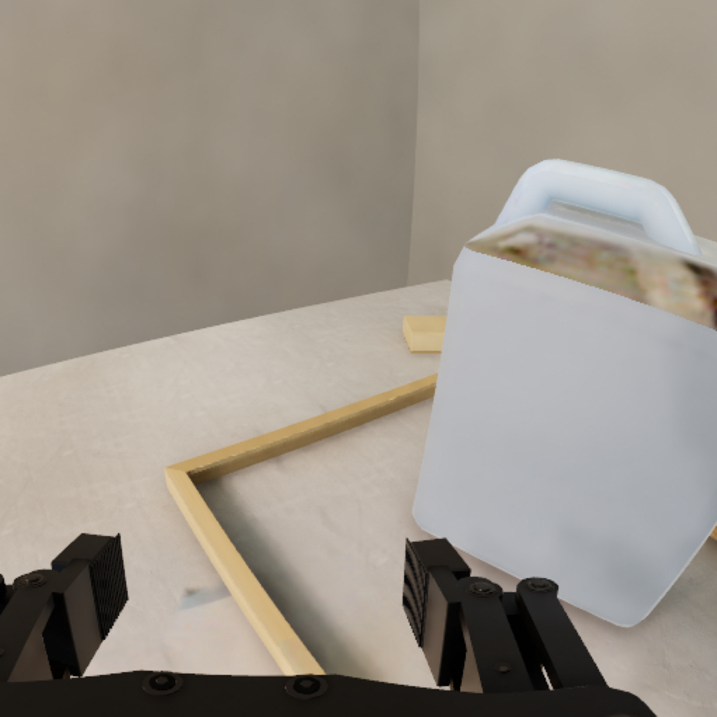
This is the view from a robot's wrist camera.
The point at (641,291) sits 19.3 cm from the camera.
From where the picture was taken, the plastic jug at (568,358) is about 21.9 cm away.
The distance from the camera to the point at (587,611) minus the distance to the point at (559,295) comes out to 5.8 cm.
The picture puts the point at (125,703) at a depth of 4.4 cm.
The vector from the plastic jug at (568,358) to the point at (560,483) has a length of 6.6 cm.
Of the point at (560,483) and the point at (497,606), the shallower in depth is the point at (497,606).
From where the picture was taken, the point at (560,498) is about 24.7 cm away.
